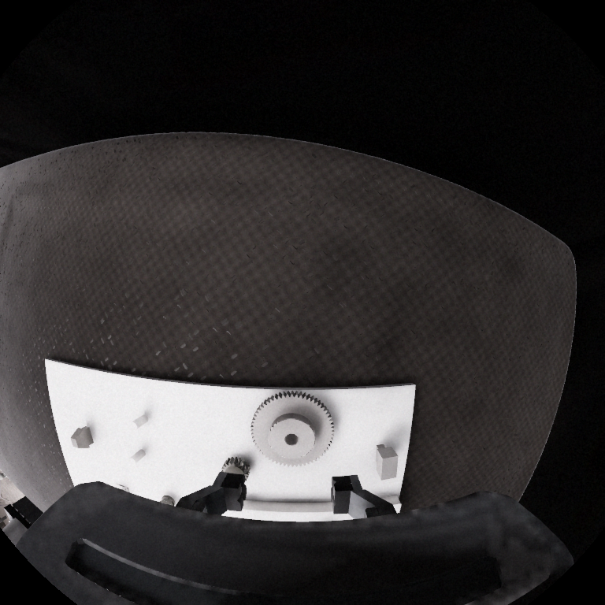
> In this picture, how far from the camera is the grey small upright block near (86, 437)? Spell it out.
Seven inches.
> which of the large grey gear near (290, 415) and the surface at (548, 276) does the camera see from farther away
The surface at (548, 276).
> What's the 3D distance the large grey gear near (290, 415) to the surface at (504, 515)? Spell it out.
Six inches.
